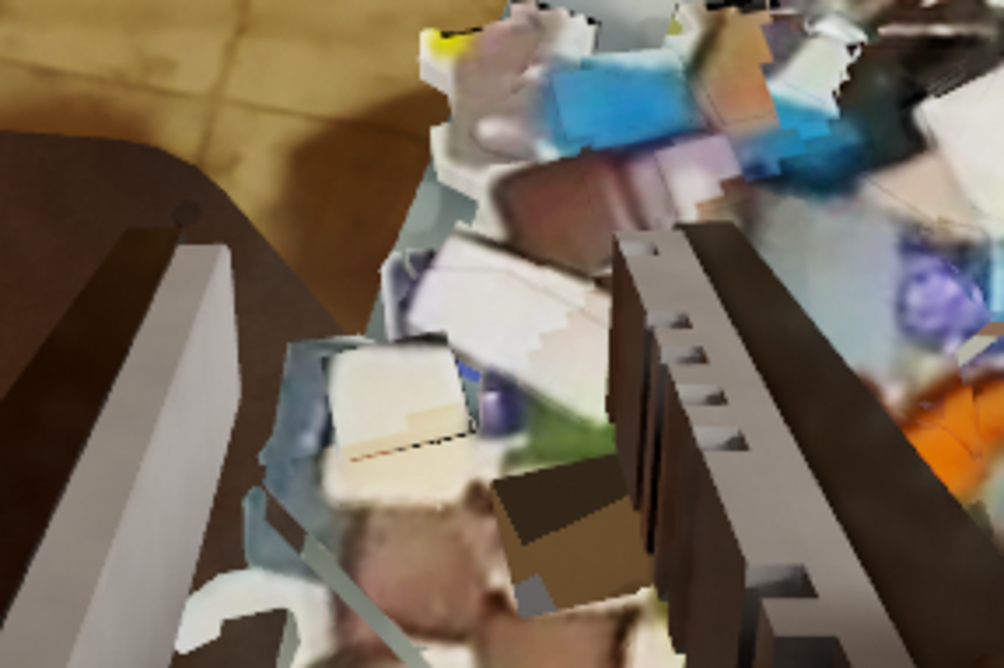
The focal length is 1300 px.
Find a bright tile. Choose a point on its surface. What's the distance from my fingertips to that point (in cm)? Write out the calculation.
Where the fingertips would meet: pixel (427, 319), depth ≈ 8.1 cm
Bright tile: pixel (582, 92), depth ≈ 12.4 cm
Forward = object depth - fingertip depth = 12.4 - 8.1 = 4.3 cm
Right of the fingertips ≈ 1.7 cm
Down from the fingertips ≈ -2.1 cm
Straight-line distance = sqrt(forward^2 + right^2 + down^2) = sqrt(4.3^2 + 1.7^2 + (-2.1)^2) = 5.1 cm
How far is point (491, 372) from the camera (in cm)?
11.5
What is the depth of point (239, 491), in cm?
52.2
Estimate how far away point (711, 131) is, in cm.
12.2
